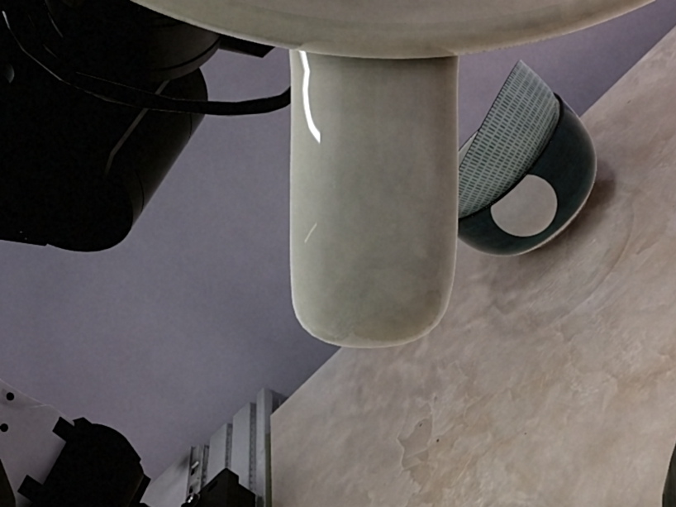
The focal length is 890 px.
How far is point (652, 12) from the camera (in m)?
0.721
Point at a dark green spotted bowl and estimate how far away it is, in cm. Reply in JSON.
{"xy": [539, 196], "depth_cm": 54.1}
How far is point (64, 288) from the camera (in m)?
0.730
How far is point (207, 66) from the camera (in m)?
0.678
